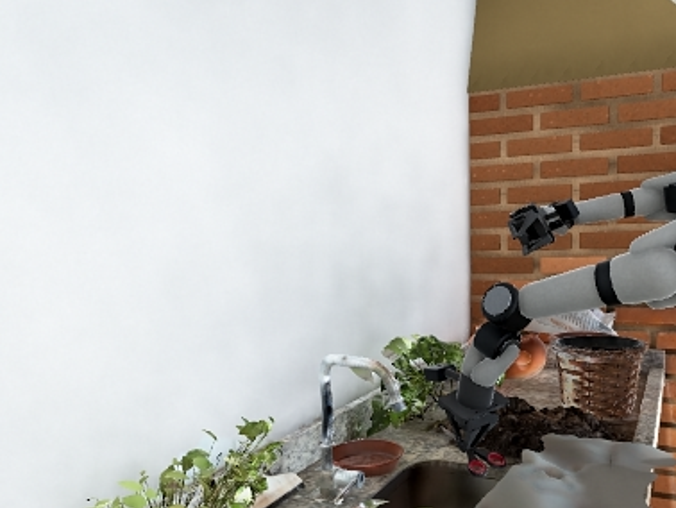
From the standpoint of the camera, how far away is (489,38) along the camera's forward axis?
205.7 centimetres

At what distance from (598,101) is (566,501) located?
4.531ft

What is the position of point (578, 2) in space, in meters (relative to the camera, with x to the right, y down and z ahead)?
(0.731, -0.759, 1.944)

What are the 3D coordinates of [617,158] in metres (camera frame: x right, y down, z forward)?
(0.812, -0.277, 1.815)

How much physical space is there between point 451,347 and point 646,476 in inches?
20.04

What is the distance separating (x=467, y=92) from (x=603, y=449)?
1.342m

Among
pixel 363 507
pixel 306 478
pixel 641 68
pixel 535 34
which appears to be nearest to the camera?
pixel 363 507

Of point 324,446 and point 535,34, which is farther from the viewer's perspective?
point 535,34

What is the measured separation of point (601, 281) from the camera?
819mm

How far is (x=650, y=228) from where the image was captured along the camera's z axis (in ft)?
5.835

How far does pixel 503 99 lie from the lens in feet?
6.491

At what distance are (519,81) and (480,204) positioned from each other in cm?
38.9

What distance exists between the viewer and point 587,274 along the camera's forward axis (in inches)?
33.02

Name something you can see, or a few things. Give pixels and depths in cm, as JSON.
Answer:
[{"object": "brown wicker pot", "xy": [608, 372], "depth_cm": 130.7}, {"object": "chrome tap", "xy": [324, 492], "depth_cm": 99.4}]

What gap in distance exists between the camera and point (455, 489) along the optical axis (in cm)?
113.0

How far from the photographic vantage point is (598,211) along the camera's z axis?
1.495 meters

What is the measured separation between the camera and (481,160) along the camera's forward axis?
6.617 feet

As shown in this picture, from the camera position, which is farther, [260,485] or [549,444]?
[549,444]
